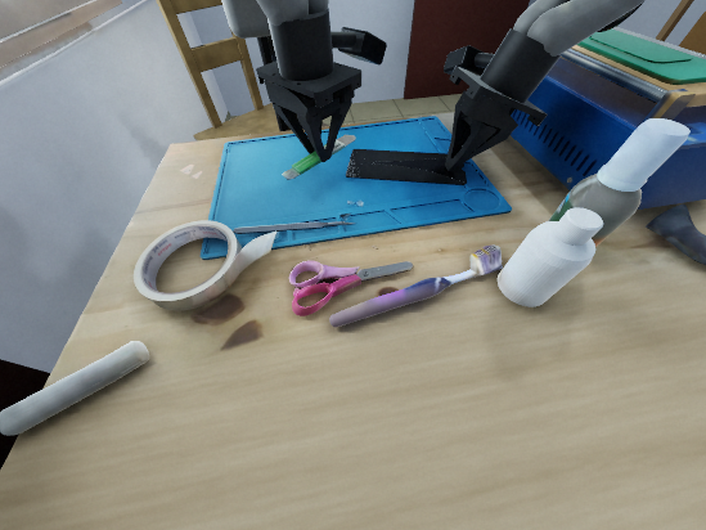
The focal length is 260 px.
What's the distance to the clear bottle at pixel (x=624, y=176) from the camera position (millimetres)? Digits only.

200

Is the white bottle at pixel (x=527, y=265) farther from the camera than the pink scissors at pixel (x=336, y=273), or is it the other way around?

pink scissors

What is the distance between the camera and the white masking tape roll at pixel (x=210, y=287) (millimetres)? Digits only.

242

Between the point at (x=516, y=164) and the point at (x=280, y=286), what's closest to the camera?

point at (x=280, y=286)

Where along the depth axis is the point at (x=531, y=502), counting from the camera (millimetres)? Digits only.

170

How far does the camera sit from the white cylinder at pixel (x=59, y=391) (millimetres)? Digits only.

194

